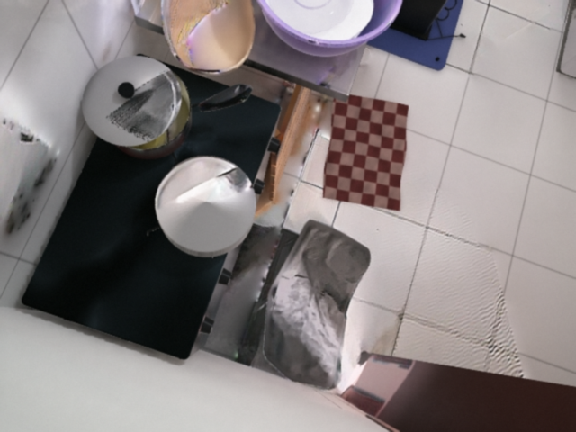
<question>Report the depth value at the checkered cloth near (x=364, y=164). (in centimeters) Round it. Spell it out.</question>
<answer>two hundred nine centimetres</answer>
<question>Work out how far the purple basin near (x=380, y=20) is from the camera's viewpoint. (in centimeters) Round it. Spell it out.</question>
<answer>one hundred eleven centimetres</answer>
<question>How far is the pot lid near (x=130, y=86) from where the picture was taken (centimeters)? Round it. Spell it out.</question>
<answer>ninety-seven centimetres</answer>
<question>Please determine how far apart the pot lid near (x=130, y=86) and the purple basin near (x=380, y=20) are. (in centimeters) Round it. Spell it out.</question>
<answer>fifty-six centimetres</answer>
